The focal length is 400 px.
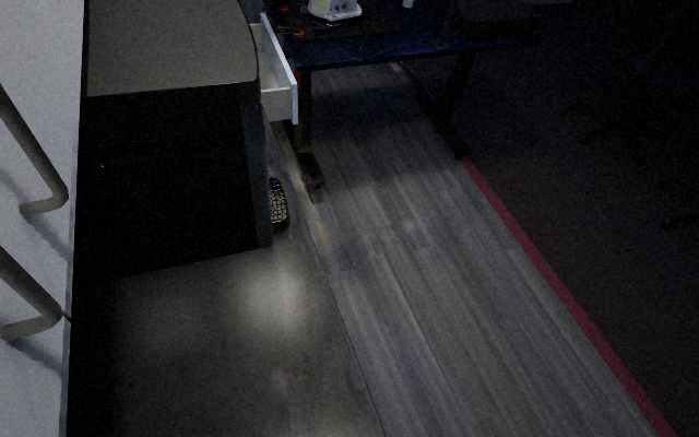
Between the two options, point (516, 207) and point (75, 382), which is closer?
point (75, 382)

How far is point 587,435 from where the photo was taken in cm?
153.6

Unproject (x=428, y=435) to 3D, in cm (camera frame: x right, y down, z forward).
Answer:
(29.0, 79.3, 147.3)

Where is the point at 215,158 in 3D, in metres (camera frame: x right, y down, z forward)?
(-0.212, -0.094, 0.638)

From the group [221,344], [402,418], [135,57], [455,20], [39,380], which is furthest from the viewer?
[455,20]

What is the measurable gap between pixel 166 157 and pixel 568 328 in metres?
1.837

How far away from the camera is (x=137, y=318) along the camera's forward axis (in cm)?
74.7

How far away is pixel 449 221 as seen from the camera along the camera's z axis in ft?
6.951

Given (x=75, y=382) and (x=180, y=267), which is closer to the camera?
(x=75, y=382)

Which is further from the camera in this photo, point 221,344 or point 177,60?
point 221,344

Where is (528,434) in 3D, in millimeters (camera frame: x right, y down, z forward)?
(671, 811, 1514)

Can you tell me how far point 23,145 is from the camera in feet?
0.698

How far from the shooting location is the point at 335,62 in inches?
60.09

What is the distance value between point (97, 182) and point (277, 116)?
886 millimetres

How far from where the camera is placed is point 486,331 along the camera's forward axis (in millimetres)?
1754

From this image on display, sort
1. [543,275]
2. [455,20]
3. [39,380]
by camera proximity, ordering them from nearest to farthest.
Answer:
[39,380], [455,20], [543,275]

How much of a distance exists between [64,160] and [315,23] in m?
1.530

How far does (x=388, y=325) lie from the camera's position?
1.721 metres

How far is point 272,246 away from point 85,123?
43.6 centimetres

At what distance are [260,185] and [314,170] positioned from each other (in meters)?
1.389

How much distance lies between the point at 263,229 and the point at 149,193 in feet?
0.775

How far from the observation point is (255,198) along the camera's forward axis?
29.11 inches

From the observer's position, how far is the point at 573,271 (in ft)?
6.585
